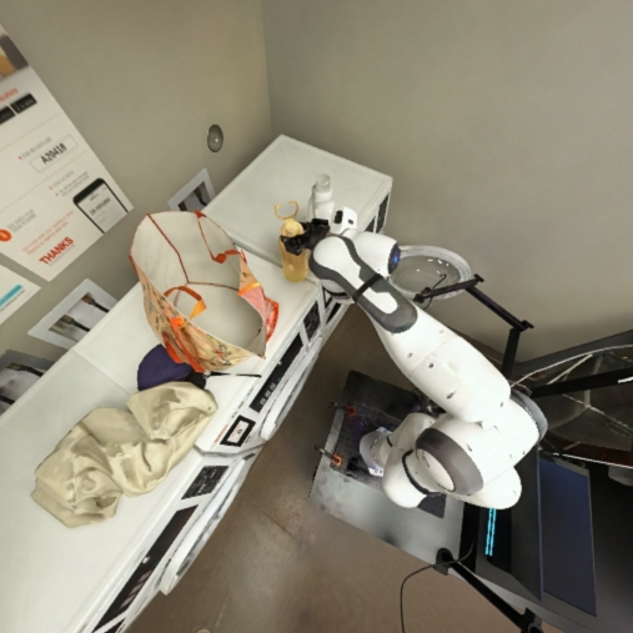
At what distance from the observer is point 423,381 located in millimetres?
415

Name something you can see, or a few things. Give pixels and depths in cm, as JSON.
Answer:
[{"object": "washing machine door", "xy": [274, 413], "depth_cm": 105.0}, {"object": "crumpled cream cloth", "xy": [68, 487], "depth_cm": 44.2}, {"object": "open laptop computer", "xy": [562, 532], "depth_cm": 88.2}]

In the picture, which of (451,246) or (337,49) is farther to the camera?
(451,246)

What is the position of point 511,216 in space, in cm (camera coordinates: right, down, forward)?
(87.0, -44.2, 130.5)

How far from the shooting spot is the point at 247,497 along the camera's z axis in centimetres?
148.5

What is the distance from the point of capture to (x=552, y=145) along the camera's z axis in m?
1.07

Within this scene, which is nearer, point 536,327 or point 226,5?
point 226,5

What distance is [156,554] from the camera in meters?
0.63

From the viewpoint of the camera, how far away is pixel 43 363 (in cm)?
80.0

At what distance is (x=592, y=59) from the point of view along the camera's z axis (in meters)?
0.89

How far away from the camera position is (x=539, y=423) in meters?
0.42

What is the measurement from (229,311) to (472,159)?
122.5 centimetres

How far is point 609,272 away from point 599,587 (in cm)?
124.1

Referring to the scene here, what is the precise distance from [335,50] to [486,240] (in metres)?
1.13

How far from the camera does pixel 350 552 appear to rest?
143.3 centimetres

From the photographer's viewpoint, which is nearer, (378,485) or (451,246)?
(378,485)

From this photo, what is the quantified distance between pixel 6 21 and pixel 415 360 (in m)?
1.13

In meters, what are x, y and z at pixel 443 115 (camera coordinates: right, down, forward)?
(0.485, -0.798, 1.131)
